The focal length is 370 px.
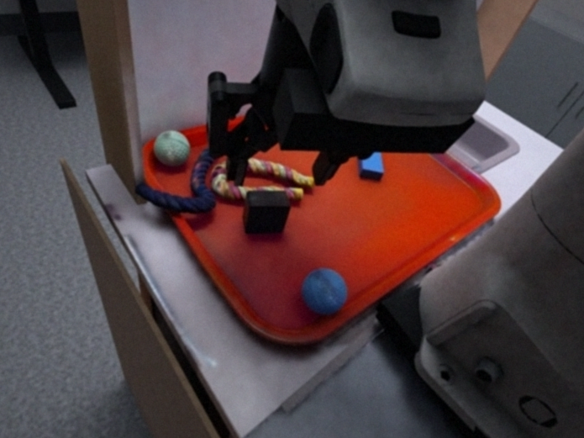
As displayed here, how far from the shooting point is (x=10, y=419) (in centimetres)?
85.2

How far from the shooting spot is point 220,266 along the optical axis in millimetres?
358

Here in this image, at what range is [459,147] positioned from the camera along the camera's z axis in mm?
732

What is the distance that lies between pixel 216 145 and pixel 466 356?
24.7 centimetres

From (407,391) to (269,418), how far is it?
0.12 meters

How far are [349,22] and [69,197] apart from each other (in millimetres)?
1418

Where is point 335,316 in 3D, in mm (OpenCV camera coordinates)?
(38, 86, 331)

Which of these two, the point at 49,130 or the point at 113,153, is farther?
the point at 49,130

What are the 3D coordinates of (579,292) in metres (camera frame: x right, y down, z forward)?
(0.171, 0.043, 0.225)

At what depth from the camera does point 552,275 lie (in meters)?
0.23

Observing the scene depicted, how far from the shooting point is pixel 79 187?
0.42 meters

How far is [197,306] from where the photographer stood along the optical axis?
332mm

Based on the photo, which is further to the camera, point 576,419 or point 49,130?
point 49,130

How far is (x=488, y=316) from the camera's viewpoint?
264 millimetres

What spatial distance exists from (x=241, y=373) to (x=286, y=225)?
0.537 feet

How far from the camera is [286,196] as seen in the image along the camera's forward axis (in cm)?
38.0

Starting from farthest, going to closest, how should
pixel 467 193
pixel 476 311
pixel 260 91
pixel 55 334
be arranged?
pixel 55 334, pixel 467 193, pixel 476 311, pixel 260 91
